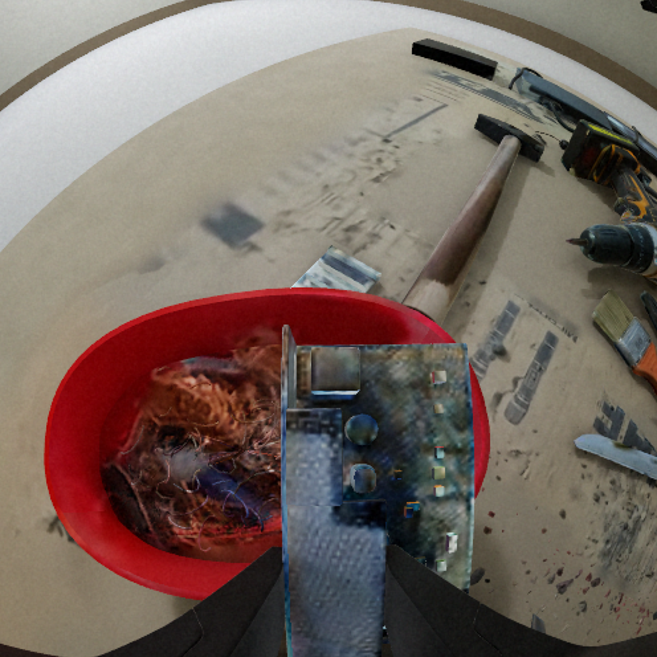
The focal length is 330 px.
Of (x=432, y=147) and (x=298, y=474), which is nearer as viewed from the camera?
(x=298, y=474)

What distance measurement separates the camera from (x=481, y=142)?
38.9 cm

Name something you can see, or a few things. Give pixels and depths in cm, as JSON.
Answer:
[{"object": "orange handled paintbrush", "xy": [612, 314], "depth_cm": 24.2}, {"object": "red plastic container", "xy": [115, 360], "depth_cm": 16.2}, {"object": "circuit board", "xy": [384, 449], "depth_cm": 8.8}, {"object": "wooden handled hammer", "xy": [464, 241], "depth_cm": 26.4}]

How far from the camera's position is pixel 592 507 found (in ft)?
0.58

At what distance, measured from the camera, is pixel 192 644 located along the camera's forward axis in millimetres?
29

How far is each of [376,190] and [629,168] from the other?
1.300 ft

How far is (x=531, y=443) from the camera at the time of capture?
207mm

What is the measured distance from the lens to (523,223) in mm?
311

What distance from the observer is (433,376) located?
9.3 centimetres

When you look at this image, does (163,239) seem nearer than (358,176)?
Yes

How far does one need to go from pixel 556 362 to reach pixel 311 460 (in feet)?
0.85

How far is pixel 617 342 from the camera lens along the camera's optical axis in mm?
232

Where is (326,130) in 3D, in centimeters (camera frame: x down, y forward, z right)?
(-26.7, 39.6, -0.2)

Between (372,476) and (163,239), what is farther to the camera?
(163,239)

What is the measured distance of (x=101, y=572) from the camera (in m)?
0.16

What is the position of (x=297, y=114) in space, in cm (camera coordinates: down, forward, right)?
(-31.7, 42.3, -4.6)

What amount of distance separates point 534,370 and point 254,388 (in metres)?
0.21

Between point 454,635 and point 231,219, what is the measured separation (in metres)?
0.34
